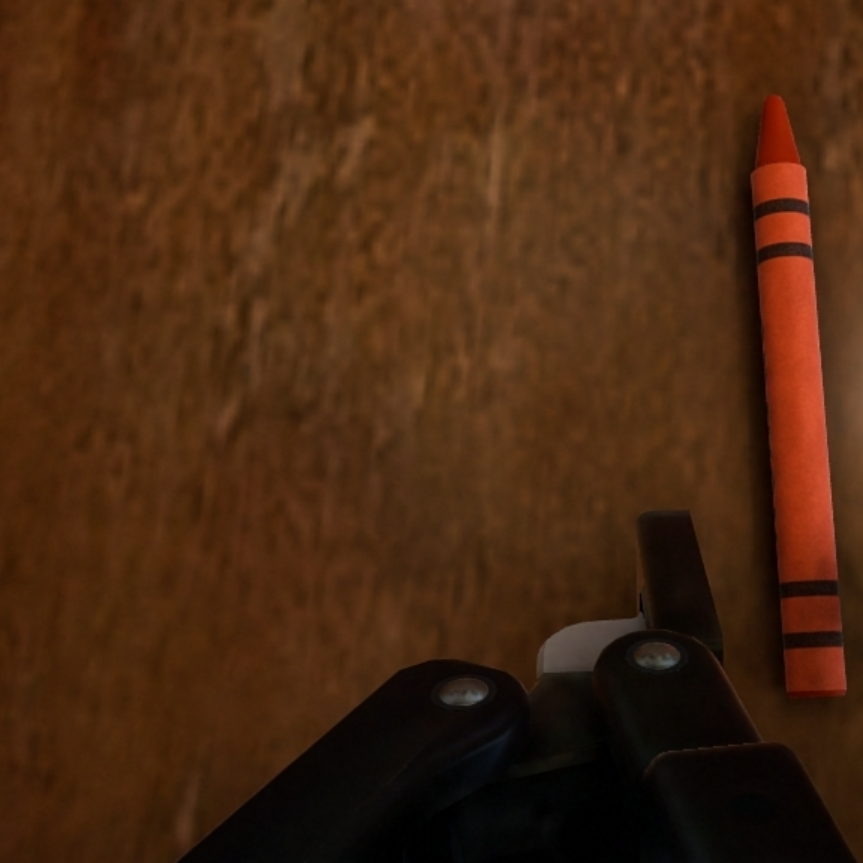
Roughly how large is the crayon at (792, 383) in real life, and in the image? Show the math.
Physical size ≈ 8.6 cm
Opposite edges: (770, 96), (817, 696)
Size in the image = sqrt((817 - 770)^2 + (696 - 96)^2) = 602 px
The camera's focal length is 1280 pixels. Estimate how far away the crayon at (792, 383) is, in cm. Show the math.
Depth = focal length * physical size / size in the image = 1280 * 8.6 / 602 = 18.3 cm
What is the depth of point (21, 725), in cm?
17.6
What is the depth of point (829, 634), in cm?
17.1
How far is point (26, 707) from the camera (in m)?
0.176
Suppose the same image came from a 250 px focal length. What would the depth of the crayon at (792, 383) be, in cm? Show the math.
Depth = focal length * physical size / size in the image = 250 * 8.6 / 602 = 3.6 cm
